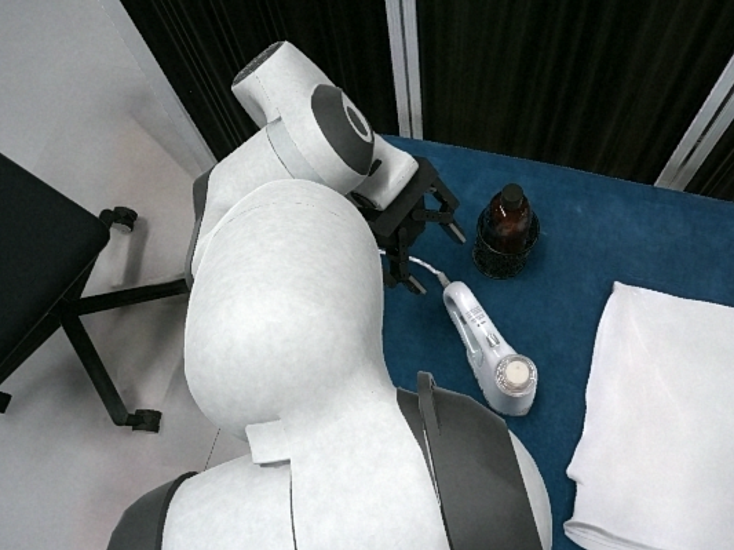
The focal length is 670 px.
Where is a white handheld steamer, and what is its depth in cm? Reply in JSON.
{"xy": [486, 346], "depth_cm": 91.1}
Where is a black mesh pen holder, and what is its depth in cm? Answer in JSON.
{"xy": [478, 263], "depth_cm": 103.1}
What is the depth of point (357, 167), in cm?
60.5
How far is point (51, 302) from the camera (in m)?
1.312
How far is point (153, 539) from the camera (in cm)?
30.1
